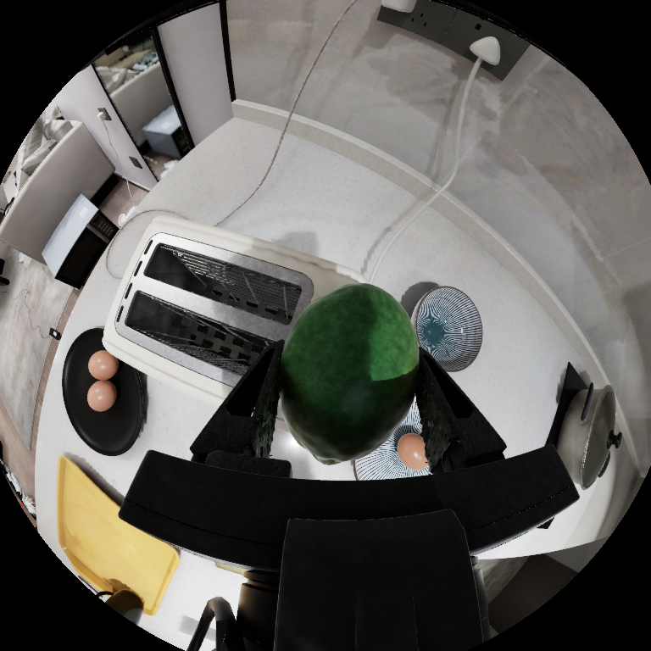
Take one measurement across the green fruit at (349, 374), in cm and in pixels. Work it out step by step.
Real span ≈ 5.4 cm
Opposite edges: (280, 374), (417, 374)
Apparent span = 417 − 280 = 137 px
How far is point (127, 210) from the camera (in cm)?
114.3
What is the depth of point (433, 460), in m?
0.069
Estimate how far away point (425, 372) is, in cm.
9.2
